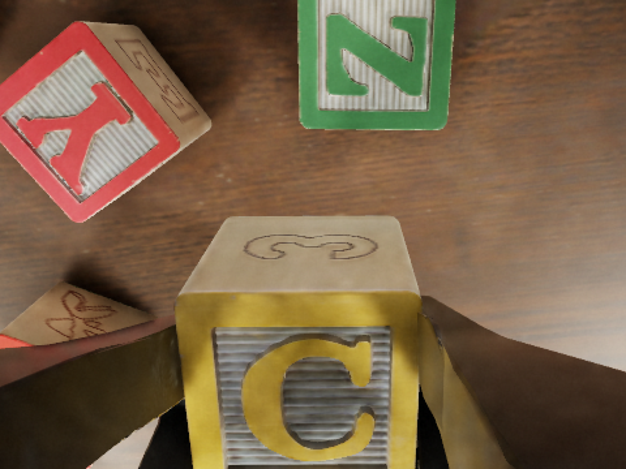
### how far away is the point at (449,71) from the camera in this shot
A) 8 inches B) 2 inches C) 4 inches
C) 4 inches

### Is the point at (622,275) at a shallower depth than the point at (213,408)?
A) Yes B) No
B) No

### Estimate the distance from the camera to the point at (582,209).
A) 3 inches B) 6 inches
B) 6 inches

### Tell me how far into the scene the point at (305,361) sits, measured from the camera.
A) 3 inches B) 1 inch
A) 3 inches

### What is the depth value of the point at (537,405), in inches? Round it.
1 inch.

### What's the distance between the point at (622,275) and the point at (537,405)?
A) 4 inches B) 6 inches
B) 6 inches

### What's the camera depth reading for the point at (343,422)?
A) 3 inches B) 2 inches
A) 3 inches

### Using depth, how far is the point at (213,408) from the point at (582,209)?
A) 5 inches B) 2 inches C) 9 inches D) 16 inches
A) 5 inches

